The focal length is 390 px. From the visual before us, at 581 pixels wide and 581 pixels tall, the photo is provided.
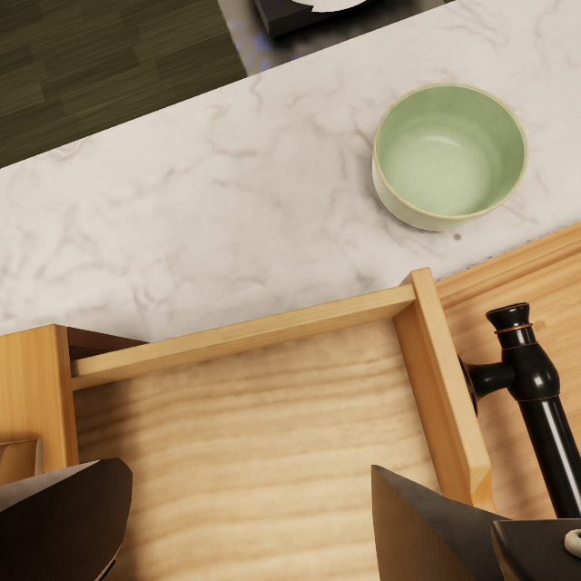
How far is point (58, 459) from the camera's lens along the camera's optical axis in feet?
0.660

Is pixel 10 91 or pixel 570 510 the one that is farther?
pixel 10 91

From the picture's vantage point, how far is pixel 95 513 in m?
0.075

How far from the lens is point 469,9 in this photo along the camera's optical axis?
390 millimetres

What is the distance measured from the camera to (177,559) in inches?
10.85

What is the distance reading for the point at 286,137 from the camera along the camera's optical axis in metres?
0.374

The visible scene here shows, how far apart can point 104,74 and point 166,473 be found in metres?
1.646

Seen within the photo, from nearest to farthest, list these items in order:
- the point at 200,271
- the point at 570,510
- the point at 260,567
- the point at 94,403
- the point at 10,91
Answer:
the point at 570,510
the point at 260,567
the point at 94,403
the point at 200,271
the point at 10,91

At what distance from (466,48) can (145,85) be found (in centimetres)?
139.8

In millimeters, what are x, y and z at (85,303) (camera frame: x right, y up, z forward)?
(-183, -12, 353)

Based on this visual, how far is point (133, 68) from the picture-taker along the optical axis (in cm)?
148.6

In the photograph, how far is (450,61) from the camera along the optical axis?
0.380 m

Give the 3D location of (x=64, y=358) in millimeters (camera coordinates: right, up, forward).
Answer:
(-125, -37, 218)

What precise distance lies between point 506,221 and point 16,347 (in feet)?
1.218

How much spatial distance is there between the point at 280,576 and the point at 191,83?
5.134 ft

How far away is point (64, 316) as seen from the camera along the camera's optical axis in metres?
0.352

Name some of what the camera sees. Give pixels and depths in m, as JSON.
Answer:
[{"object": "green bowl", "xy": [451, 147], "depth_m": 0.354}]

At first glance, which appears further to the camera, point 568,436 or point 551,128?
point 551,128
